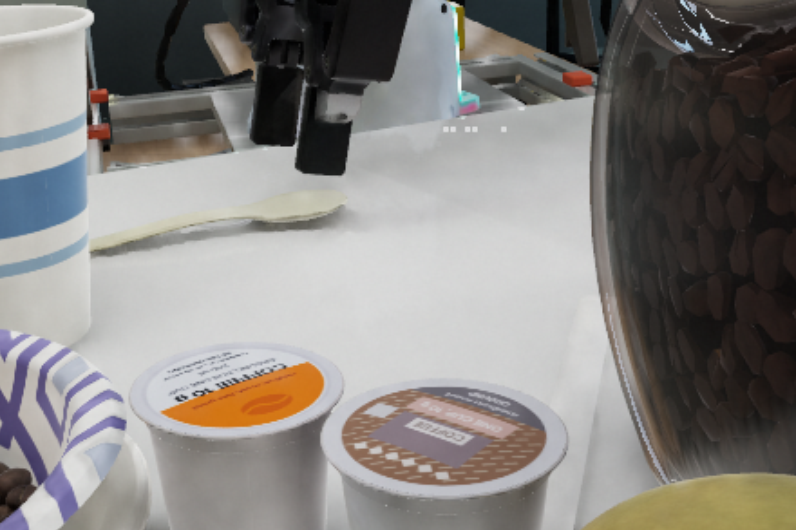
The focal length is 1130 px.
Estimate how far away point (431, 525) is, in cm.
21.8
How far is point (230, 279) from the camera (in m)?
0.462
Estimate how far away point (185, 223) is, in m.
0.508
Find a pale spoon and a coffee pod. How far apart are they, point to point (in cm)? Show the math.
Pale spoon: at (315, 205), depth ≈ 53.8 cm
Coffee pod: at (234, 445), depth ≈ 24.5 cm
Offset across the image ≈ 7.5 cm
Depth offset = 53.8 − 24.5 = 29.3 cm
Straight-line distance = √(offset across the image² + depth offset²) = √(7.5² + 29.3²) = 30.2 cm
